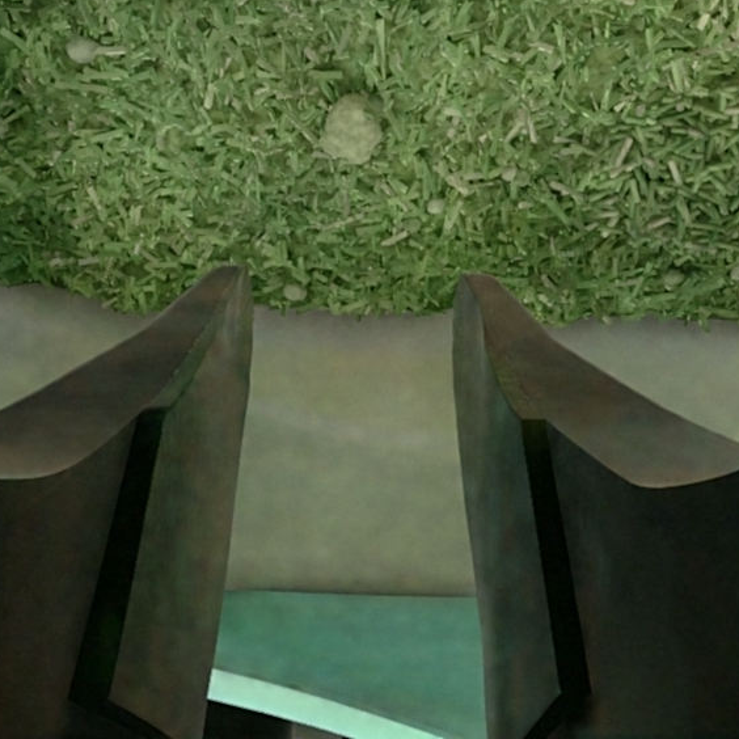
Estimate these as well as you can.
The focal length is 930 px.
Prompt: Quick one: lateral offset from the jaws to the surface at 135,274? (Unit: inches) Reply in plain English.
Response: 2.4 inches to the left to line up with the surface at 135,274.

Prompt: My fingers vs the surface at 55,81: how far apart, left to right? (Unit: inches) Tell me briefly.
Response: It's 2.7 inches to the left.

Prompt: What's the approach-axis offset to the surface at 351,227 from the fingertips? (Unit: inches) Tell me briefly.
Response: 2.8 inches ahead.

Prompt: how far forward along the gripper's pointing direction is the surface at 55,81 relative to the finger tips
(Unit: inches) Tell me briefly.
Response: It's 3.0 inches.

